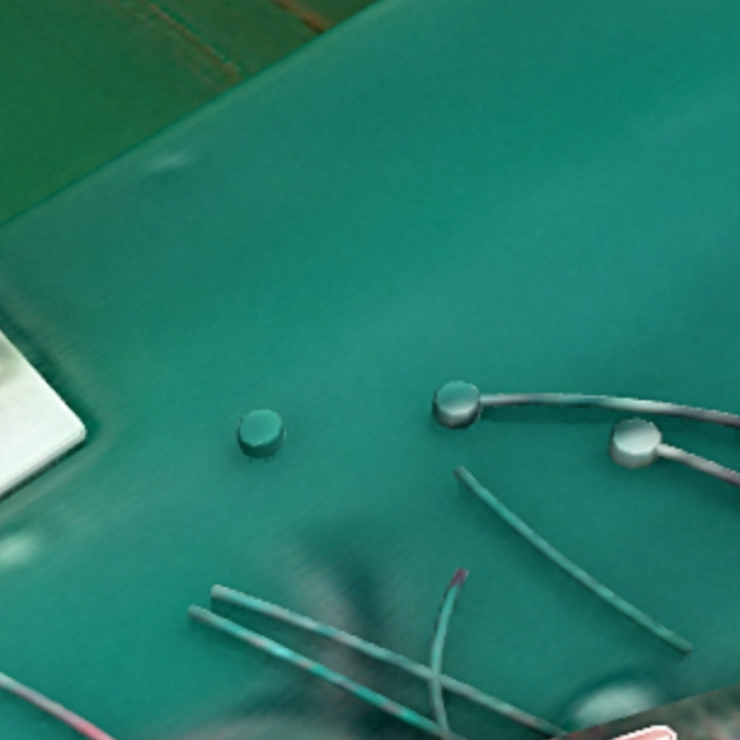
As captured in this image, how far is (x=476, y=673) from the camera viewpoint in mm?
167

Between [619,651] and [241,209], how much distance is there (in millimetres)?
84

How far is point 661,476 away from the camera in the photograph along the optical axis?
18.3cm

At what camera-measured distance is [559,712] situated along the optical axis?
163 millimetres

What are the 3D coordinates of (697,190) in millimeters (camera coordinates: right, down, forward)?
(43, -24, 214)

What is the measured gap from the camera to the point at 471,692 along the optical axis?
16.2cm

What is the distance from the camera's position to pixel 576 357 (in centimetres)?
19.6

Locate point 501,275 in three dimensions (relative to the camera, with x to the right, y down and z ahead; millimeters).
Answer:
(17, -12, 206)

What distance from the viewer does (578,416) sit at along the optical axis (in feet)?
0.62

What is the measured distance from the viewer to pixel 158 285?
207 mm

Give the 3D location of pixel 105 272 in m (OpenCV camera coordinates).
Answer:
(-0.036, -0.013, 0.209)

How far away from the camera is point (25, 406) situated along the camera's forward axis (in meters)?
0.19

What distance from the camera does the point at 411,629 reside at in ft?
0.56
